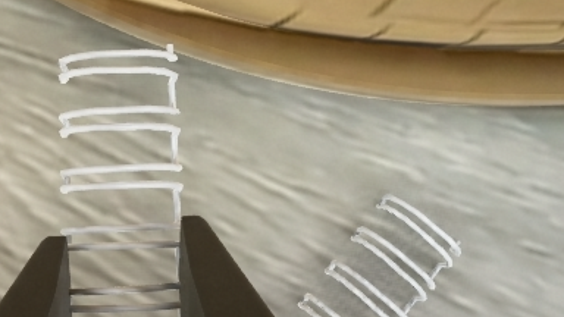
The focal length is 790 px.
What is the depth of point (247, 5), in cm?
14.7
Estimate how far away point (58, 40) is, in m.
0.165
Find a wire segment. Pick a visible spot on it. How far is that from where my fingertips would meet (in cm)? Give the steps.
Where the fingertips would meet: at (124, 256), depth ≈ 11.4 cm
Wire segment: at (82, 112), depth ≈ 11.5 cm
Forward = object depth − fingertip depth = 11.5 − 11.4 = 0.1 cm
Right of the fingertips ≈ -0.6 cm
Down from the fingertips ≈ -2.1 cm
Total distance = √(forward² + right² + down²) = √(0.1² + (-0.6)² + (-2.1)²) = 2.2 cm
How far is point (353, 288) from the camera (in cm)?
14.9
